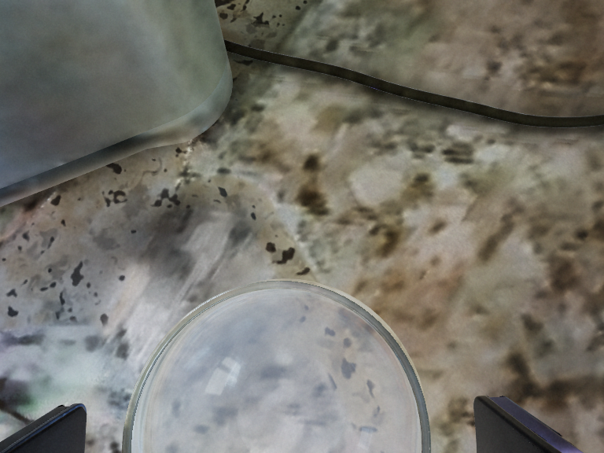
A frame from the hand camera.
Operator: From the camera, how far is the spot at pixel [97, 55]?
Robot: about 152 millimetres
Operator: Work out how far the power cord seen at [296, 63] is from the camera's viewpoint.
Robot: about 232 millimetres
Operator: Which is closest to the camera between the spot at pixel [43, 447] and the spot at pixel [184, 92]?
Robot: the spot at pixel [43, 447]
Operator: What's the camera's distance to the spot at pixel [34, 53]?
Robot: about 141 millimetres
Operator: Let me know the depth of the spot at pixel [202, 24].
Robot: about 173 millimetres
